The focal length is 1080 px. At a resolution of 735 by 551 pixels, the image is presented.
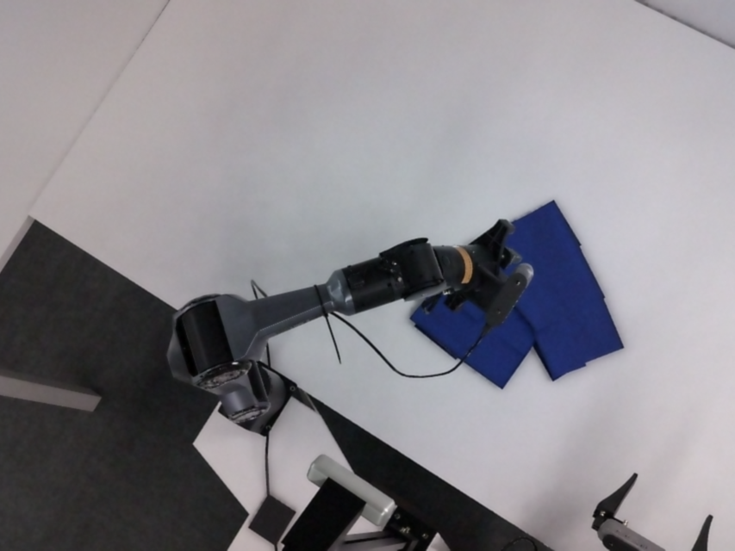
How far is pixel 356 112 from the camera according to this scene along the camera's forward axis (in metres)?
1.74

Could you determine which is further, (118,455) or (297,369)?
(118,455)

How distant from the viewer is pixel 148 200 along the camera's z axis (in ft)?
5.83

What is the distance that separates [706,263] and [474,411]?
408mm

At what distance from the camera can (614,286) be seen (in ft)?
5.27

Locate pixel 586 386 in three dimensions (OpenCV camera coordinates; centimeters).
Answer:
(32.2, 16.3, 158.5)

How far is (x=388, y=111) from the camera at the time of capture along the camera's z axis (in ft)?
5.68

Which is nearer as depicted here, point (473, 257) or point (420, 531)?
point (473, 257)

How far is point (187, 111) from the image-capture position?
1797 mm

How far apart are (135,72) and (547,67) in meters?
0.69

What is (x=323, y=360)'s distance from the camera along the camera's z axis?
1669 millimetres

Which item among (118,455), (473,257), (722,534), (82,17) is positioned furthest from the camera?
(118,455)

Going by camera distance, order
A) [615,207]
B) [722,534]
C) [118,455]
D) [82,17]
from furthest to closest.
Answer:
[118,455]
[82,17]
[615,207]
[722,534]

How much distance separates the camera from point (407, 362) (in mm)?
1643

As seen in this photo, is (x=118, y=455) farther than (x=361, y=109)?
Yes

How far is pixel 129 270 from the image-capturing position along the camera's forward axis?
1.76 meters

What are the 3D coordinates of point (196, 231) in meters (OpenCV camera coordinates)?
(-0.275, -0.072, 1.751)

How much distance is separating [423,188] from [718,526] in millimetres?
661

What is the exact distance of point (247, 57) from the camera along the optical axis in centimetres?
179.6

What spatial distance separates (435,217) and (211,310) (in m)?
0.52

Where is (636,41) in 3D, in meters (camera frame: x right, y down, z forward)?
(0.419, -0.365, 1.675)

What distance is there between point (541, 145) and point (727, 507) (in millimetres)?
602

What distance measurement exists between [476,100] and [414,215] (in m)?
0.21
